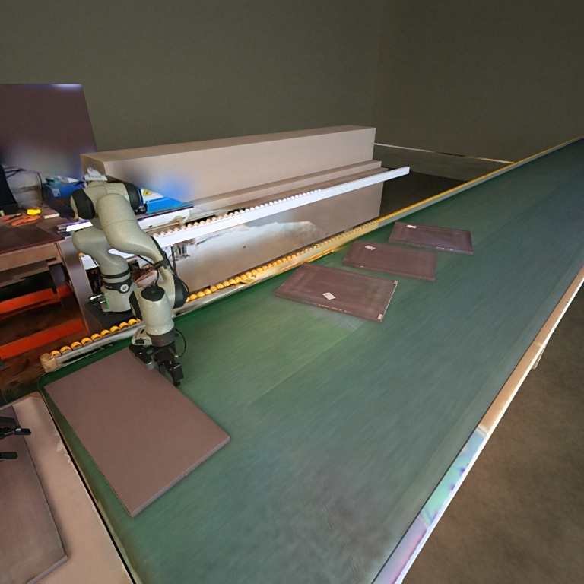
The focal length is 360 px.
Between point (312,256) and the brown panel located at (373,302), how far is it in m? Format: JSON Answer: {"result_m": 0.61}
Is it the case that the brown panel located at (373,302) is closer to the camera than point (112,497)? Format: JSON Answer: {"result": false}
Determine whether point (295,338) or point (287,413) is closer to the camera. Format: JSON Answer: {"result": "point (287,413)"}
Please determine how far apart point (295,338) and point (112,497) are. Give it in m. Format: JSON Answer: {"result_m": 0.82}
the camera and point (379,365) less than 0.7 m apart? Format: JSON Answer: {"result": false}
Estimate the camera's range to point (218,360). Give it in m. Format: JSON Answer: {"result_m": 1.38}
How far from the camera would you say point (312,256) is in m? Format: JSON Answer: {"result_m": 2.20}
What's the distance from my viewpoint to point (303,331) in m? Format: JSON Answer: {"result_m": 1.54}
